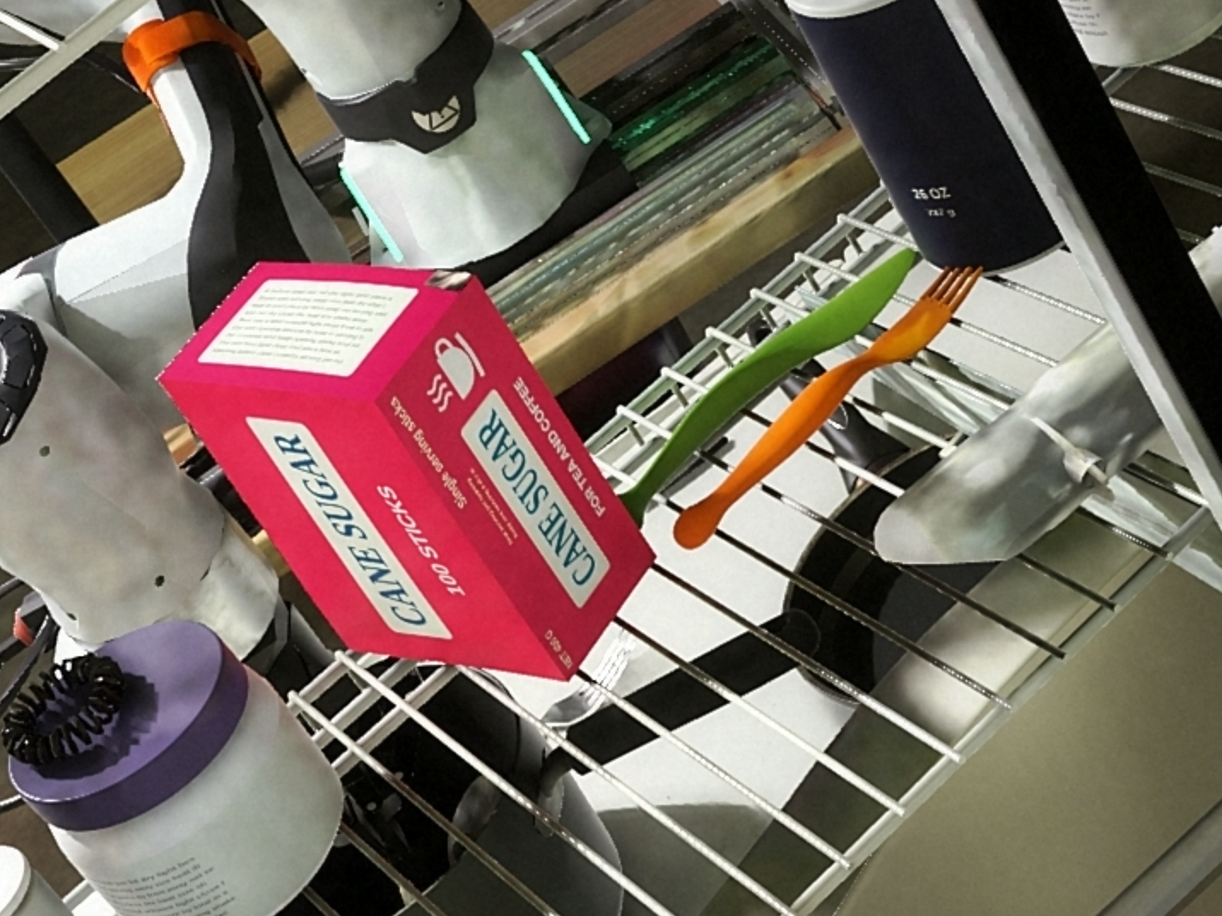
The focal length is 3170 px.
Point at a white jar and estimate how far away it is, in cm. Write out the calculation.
Position in the image: (287, 809)
Opposite edges: (114, 910), (315, 743)
Size in pixels = sqrt((315 - 114)**2 + (910 - 743)**2) = 261 px
Physical size ~ 9.3 cm
Depth = focal length * physical size / size in pixels = 3170 * 9.3 / 261 = 113.0 cm
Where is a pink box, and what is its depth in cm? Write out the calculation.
Position in the image: (486, 561)
Opposite edges: (271, 263), (565, 681)
Size in pixels = sqrt((565 - 271)**2 + (681 - 263)**2) = 511 px
Physical size ~ 19.3 cm
Depth = focal length * physical size / size in pixels = 3170 * 19.3 / 511 = 119.7 cm
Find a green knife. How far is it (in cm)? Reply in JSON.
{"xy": [822, 320], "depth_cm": 126.9}
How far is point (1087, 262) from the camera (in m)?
1.006
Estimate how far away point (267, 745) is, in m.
1.137
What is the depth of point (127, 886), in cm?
113.2
